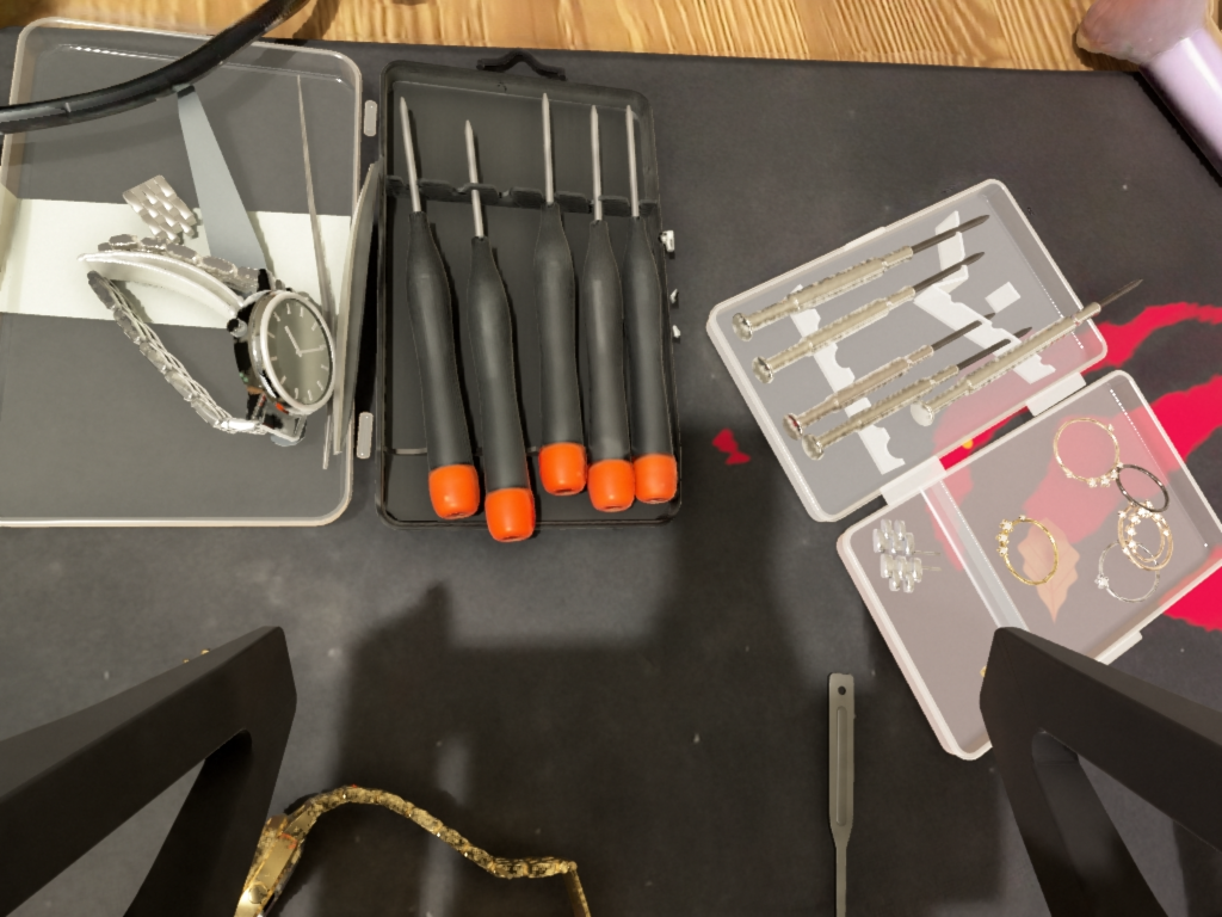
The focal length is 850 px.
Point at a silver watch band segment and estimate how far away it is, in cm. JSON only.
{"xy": [147, 198], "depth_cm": 20.1}
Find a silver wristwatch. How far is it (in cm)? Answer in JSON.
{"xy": [295, 352], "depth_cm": 18.6}
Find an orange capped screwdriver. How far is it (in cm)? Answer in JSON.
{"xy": [647, 388], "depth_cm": 21.3}
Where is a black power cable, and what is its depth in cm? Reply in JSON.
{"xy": [178, 78], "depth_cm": 19.7}
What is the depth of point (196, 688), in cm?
9.4
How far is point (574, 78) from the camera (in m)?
0.247
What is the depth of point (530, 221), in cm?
22.8
